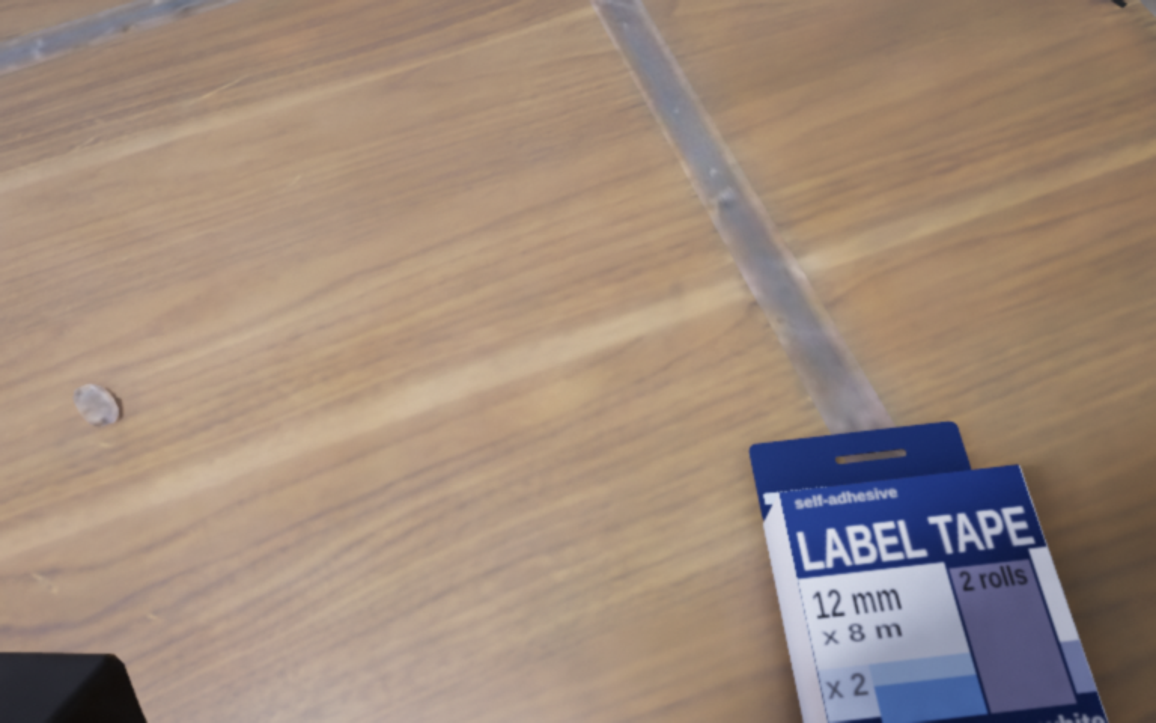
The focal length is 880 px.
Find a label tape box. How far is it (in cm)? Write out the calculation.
Location: (869, 550)
Endpoints: (781, 613), (1052, 558)
Size in the image = sqrt((1052 - 781)^2 + (613 - 558)^2) = 277 px
Actual size: about 8.3 cm
Distance from the camera = focal length * actual size / size in the image = 880 * 8.3 / 277 = 26.4 cm
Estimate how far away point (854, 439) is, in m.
0.324
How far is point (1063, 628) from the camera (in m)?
0.259
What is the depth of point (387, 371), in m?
0.349
